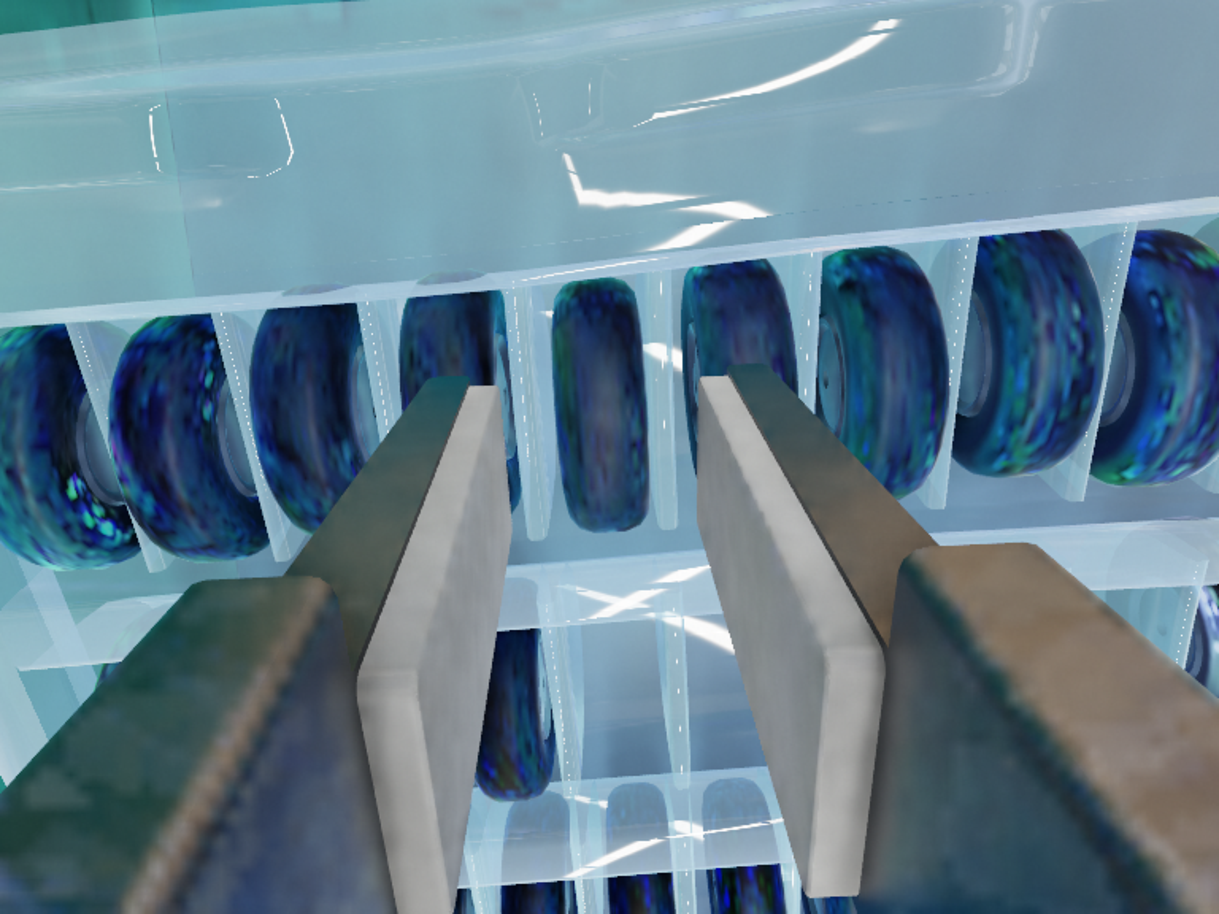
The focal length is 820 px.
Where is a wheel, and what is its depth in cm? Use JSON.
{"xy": [594, 419], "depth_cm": 12.3}
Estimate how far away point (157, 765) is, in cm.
2.7
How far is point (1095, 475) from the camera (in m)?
0.144
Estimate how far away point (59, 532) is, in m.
0.130
